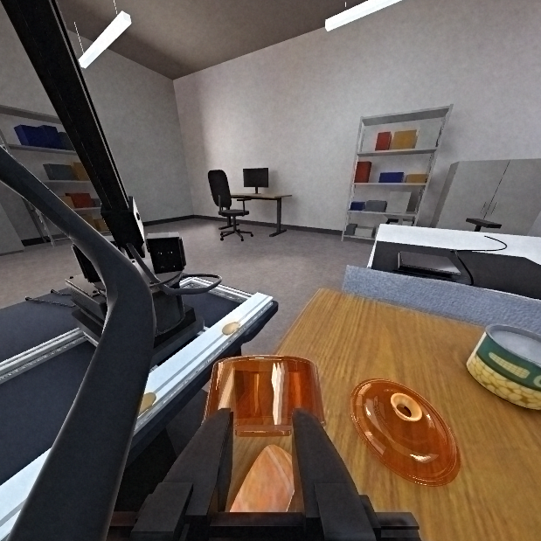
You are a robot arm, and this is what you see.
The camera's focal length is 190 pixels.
From the lens, the dark grey square box at column 431, row 267 is about 454 mm away.
Relative to the camera, the point at column 467, row 508 sits at a depth of 129 mm.
The camera sees the point at column 85, row 283 at a depth of 295 mm.
From the viewpoint of this photo, the orange transparent lid at column 392, row 420 is 167 mm away.
